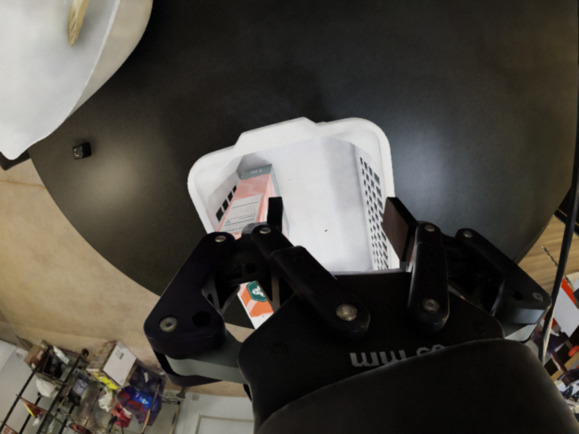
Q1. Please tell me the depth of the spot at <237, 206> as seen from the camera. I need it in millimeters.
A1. It's 277 millimeters away.

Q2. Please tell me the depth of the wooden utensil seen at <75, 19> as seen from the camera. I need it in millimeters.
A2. It's 241 millimeters away.

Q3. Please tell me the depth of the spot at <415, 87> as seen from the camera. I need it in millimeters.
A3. It's 315 millimeters away.

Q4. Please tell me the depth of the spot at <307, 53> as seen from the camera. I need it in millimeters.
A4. It's 304 millimeters away.

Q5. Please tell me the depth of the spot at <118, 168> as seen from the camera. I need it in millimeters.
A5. It's 382 millimeters away.

